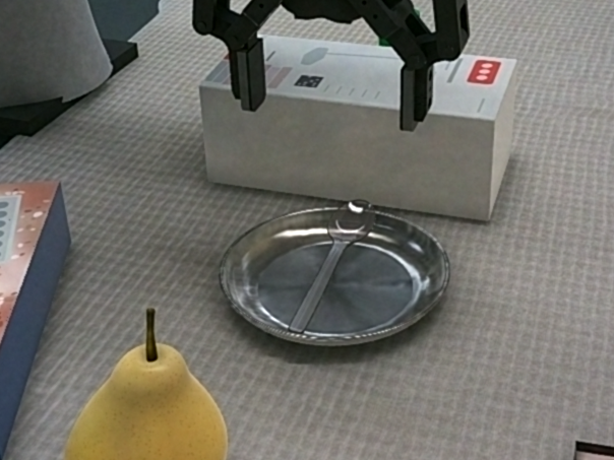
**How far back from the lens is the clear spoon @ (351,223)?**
The estimated depth of the clear spoon @ (351,223) from the camera is 677 mm.

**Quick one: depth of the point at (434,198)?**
The photo places the point at (434,198) at a depth of 700 mm.

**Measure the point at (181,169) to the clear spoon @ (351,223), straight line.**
The Euclidean distance from the point at (181,169) to the clear spoon @ (351,223) measures 165 mm.

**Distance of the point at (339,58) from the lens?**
The depth at the point at (339,58) is 747 mm.

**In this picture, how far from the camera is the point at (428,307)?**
Measured from the camera, the point at (428,307) is 592 mm away.

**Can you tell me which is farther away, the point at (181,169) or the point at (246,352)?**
Between the point at (181,169) and the point at (246,352), the object deeper in the scene is the point at (181,169).

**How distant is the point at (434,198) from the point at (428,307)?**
Straight-line distance, the point at (428,307) to the point at (434,198): 128 mm.

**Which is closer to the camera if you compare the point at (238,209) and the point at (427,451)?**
Between the point at (238,209) and the point at (427,451), the lens is nearest to the point at (427,451).

